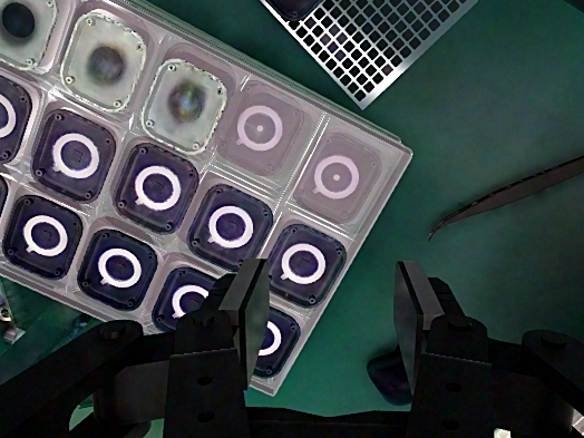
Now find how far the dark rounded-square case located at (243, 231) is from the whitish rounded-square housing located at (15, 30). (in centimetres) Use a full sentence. The actual distance between the whitish rounded-square housing located at (15, 30) and the dark rounded-square case located at (243, 231) is close to 14.5 cm.
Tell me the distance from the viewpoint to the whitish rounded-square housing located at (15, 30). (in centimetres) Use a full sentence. The range from the camera to the whitish rounded-square housing located at (15, 30) is 24.0 cm.
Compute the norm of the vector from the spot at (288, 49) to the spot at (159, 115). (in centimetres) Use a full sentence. Measured in 3D, the distance from the spot at (288, 49) to the spot at (159, 115) is 8.0 cm.
